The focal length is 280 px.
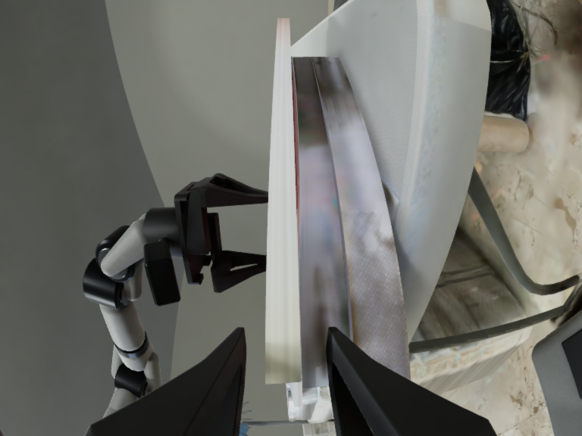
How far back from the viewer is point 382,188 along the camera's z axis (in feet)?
0.60

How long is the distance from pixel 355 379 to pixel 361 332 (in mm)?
79

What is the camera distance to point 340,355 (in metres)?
0.08

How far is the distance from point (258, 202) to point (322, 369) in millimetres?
174

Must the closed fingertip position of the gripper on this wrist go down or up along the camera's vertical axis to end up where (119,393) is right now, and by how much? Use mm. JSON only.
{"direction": "down", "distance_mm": 290}

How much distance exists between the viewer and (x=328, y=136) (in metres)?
0.21

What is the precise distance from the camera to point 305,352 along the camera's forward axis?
142 mm

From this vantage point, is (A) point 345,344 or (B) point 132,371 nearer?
(A) point 345,344

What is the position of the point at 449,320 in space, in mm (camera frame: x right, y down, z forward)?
(477, 308, 707)

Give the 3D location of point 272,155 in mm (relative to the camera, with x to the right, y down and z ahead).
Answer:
(-9, -30, 133)

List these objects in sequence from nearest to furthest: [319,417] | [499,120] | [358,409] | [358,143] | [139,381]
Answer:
[358,409], [358,143], [139,381], [499,120], [319,417]

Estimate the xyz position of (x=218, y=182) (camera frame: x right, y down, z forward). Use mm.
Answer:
(-77, -38, 290)

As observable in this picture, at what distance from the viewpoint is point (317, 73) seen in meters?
0.24

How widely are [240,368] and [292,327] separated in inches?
1.04

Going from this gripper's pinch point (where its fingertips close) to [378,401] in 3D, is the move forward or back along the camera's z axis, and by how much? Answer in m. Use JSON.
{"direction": "back", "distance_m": 0.057}

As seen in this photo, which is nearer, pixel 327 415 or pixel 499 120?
pixel 499 120

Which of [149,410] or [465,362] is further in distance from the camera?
[465,362]

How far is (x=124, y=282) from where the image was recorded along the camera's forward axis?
0.990ft

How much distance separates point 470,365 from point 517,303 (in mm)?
288

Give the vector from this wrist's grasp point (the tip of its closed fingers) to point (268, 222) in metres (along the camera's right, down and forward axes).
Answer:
(-0.007, -0.048, 0.007)

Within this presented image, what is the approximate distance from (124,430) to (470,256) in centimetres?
115.1

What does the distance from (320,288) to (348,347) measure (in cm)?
7.6

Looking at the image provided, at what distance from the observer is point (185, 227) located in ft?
0.85

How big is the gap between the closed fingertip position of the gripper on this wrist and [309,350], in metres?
0.04

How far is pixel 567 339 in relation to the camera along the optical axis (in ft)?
1.14

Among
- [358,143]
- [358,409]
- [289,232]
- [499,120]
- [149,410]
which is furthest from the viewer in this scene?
[499,120]

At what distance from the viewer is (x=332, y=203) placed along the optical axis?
0.18 m
